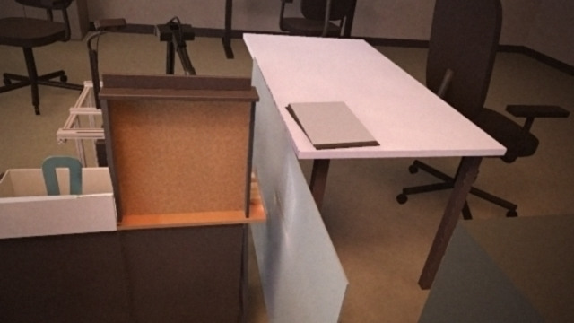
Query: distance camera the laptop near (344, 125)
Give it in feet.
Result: 4.4 ft, roughly.
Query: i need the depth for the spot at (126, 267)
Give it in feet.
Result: The depth is 3.8 ft.
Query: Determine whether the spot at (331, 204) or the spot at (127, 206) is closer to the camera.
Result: The spot at (127, 206), by the look of it.
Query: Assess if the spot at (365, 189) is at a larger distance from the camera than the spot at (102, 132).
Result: yes
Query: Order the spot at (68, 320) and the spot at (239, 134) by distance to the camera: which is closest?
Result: The spot at (239, 134) sits closer.
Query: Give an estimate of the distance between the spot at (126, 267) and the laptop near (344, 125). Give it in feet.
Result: Straight line: 2.6 ft.
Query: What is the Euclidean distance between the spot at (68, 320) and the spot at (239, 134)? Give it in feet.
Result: ~2.5 ft
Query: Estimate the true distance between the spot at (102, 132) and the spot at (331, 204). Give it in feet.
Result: Roughly 4.0 ft in a straight line.
